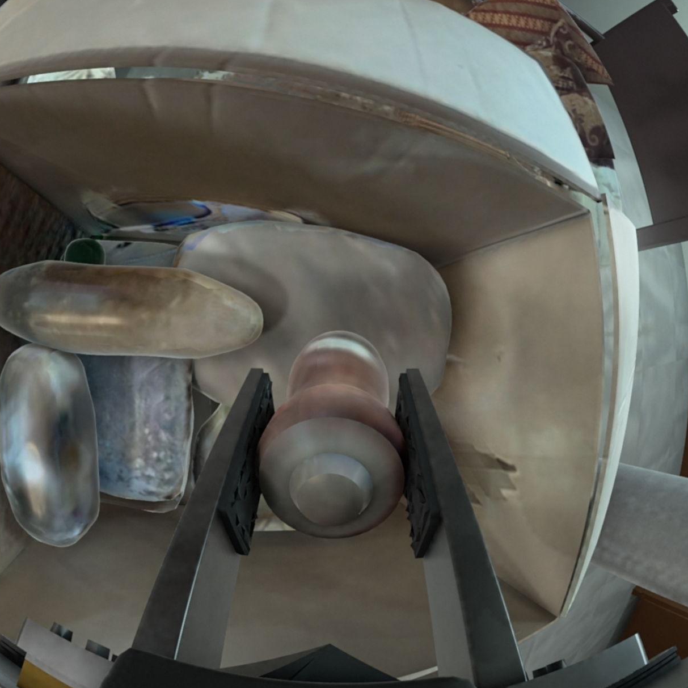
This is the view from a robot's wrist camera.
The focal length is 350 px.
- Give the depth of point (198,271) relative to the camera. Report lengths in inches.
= 10
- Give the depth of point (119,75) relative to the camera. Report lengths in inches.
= 26
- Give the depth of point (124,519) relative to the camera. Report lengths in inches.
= 12
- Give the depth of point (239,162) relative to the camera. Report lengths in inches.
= 7
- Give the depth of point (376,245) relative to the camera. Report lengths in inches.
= 12
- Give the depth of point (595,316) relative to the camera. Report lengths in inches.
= 8
